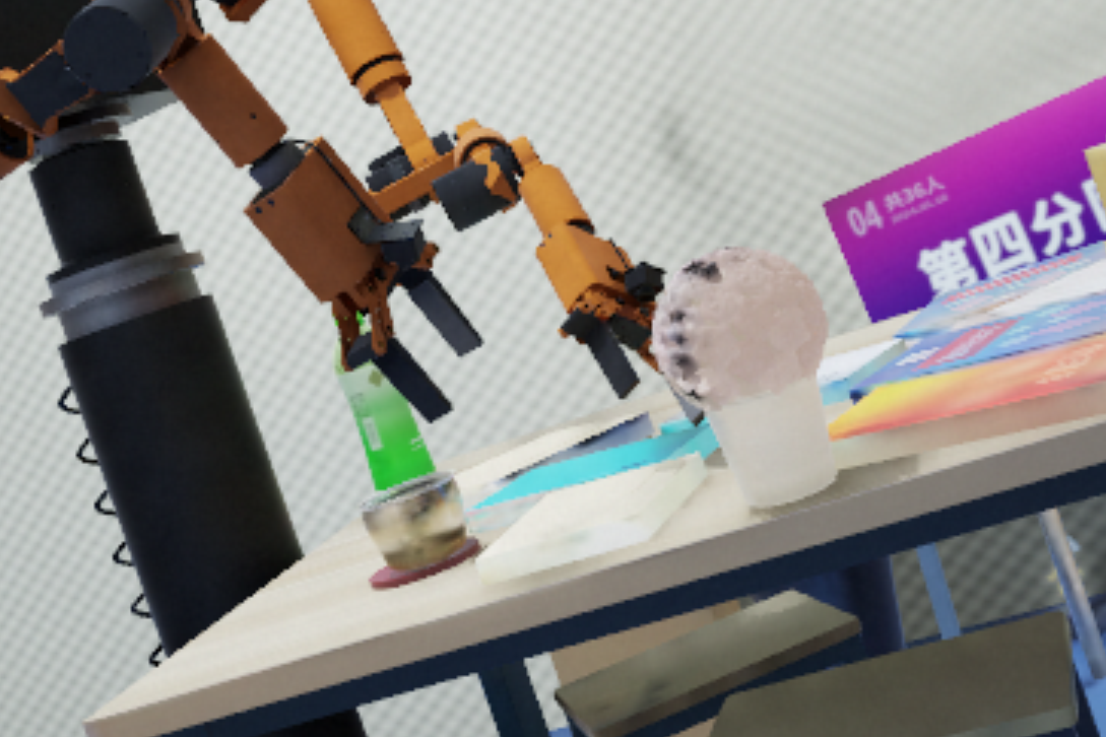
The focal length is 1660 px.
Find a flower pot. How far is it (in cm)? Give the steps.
Position in the image: (757, 354)
Opposite edges: (735, 246), (750, 505)
Span in the image = sqrt((750 - 735)^2 + (505 - 246)^2) = 259 px
Real span ≈ 17.4 cm
Depth = focal length * real span / span in the image = 1660 * 17.4 / 259 = 111.5 cm
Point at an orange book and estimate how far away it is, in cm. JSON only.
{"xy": [1055, 391], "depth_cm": 105.4}
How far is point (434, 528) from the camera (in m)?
1.278
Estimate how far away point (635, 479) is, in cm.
127.3
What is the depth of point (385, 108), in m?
1.822
